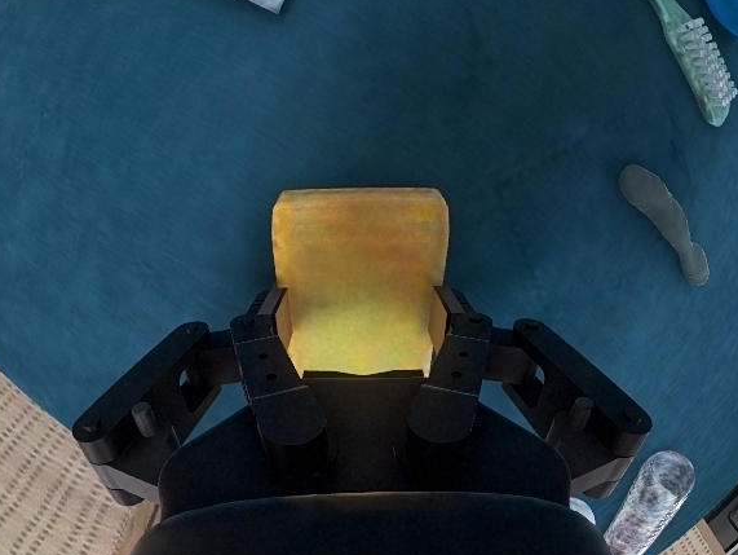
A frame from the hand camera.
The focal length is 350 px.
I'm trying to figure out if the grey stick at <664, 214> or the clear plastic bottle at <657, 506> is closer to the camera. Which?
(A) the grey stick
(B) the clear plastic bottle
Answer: A
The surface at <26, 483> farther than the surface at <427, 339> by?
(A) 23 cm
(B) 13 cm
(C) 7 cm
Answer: B
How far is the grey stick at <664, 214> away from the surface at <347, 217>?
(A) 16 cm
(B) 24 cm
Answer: A
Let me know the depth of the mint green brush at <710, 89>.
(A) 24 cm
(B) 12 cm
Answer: B
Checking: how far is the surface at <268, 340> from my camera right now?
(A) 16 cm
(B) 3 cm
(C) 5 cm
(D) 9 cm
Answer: D
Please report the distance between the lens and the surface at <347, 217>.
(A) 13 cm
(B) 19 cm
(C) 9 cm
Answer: A
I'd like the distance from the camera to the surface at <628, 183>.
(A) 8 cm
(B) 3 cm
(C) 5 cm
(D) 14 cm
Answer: D
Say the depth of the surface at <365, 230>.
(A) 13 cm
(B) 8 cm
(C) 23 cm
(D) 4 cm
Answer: A
